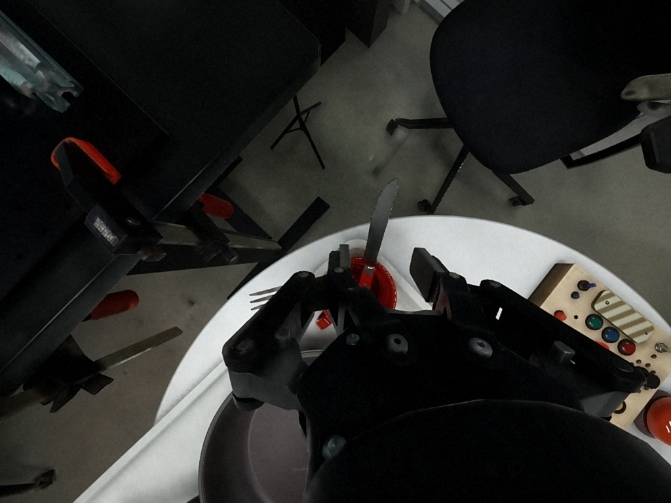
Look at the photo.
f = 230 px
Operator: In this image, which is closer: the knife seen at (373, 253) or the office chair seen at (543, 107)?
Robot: the knife
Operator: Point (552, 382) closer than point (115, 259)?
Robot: yep
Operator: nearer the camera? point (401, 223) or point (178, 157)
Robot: point (178, 157)
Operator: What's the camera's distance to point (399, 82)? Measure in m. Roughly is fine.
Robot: 1.10 m
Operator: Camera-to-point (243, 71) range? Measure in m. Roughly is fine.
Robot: 0.18 m
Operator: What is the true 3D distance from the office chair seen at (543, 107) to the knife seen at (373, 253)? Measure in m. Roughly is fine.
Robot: 0.72 m
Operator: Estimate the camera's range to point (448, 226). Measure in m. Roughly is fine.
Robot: 0.36 m
